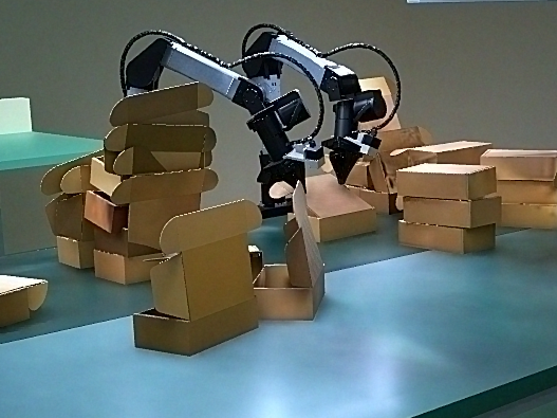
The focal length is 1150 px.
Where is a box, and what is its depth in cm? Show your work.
Pixel: (168, 141)
Edge pixels: (160, 162), (161, 124)
Size in the image = sqrt((161 - 160)**2 + (162 - 124)**2) = 38 px
Actual size ~ 7.5 cm
Distance from the camera = focal length * actual size / size in the image = 1150 * 7.5 / 38 = 227.0 cm
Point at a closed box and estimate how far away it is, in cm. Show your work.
Pixel: (489, 210)
Edge pixels: (403, 212), (501, 211)
Size in the image = sqrt((501 - 403)**2 + (212 - 211)**2) = 98 px
Actual size ~ 21.7 cm
Distance from the camera = focal length * actual size / size in the image = 1150 * 21.7 / 98 = 254.6 cm
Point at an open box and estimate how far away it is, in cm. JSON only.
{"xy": [276, 293], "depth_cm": 197.5}
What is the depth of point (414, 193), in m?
2.527
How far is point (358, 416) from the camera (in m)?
1.514
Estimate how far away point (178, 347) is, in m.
1.799
